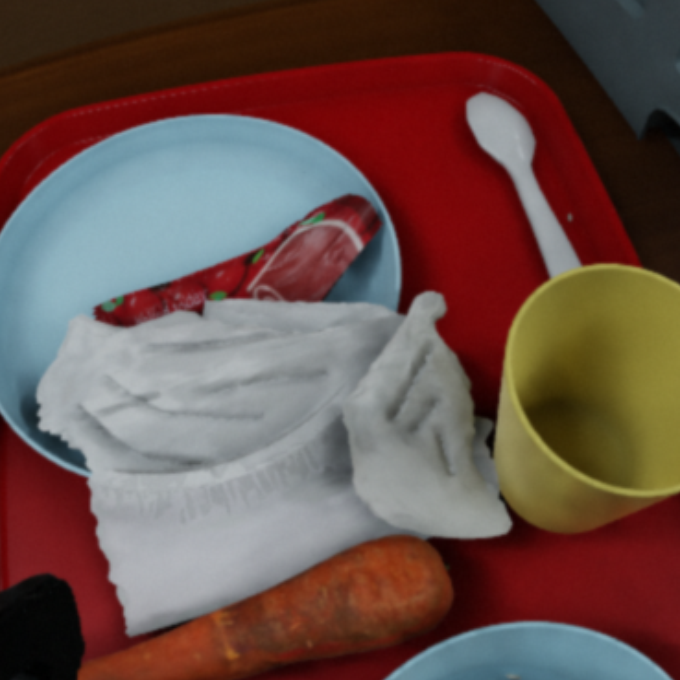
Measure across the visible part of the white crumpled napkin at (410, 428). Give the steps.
Physical span ≈ 4.6 cm
Opposite edges: (350, 446), (473, 410)
Span in the image = √((473 − 350)² + (446 − 410)²) = 128 px
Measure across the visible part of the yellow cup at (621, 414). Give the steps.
Physical span ≈ 8.1 cm
Opposite edges: (609, 523), (638, 267)
Span in the image = √((638 − 609)² + (523 − 267)²) = 258 px
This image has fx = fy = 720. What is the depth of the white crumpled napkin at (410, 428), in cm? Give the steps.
Distance from the camera = focal length × physical span / span in the image = 720 × 4.6 / 128 = 25.9 cm
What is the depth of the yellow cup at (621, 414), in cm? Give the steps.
Distance from the camera = focal length × physical span / span in the image = 720 × 8.1 / 258 = 22.6 cm
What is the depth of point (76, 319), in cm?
25.9
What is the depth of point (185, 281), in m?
0.293
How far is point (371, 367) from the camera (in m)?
0.252
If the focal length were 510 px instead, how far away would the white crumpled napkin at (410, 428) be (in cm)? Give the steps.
Distance from the camera = focal length × physical span / span in the image = 510 × 4.6 / 128 = 18.3 cm
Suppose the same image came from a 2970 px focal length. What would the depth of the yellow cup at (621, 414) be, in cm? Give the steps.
Distance from the camera = focal length × physical span / span in the image = 2970 × 8.1 / 258 = 93.2 cm
